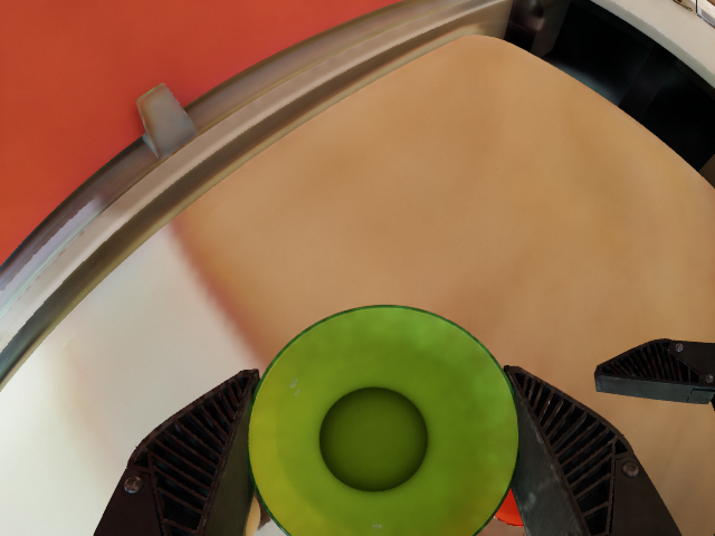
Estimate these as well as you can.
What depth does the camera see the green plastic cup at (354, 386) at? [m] approximately 0.163 meters
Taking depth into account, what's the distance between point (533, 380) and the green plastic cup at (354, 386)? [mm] approximately 89 millimeters
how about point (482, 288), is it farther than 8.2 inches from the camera yes
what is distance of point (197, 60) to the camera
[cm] approximately 30.9 centimeters
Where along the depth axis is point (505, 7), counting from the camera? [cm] approximately 63.4 centimeters
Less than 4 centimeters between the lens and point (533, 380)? no
